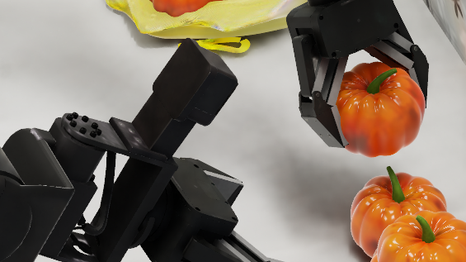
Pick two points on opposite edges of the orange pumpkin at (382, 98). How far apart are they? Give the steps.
Actual size ≈ 8.0 cm
Edges: (367, 156), (391, 67)
Size in pixels = √((391 - 367)² + (156 - 67)²) = 92 px
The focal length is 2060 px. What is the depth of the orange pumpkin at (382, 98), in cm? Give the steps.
Distance from the camera = focal length · actual size / size in pixels = 2060 · 8.0 / 92 = 179.1 cm
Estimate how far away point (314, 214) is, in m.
1.91
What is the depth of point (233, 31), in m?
2.13
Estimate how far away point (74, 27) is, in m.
2.18
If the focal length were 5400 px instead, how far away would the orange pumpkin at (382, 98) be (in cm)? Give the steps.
Distance from the camera = focal length · actual size / size in pixels = 5400 · 8.0 / 92 = 469.6 cm
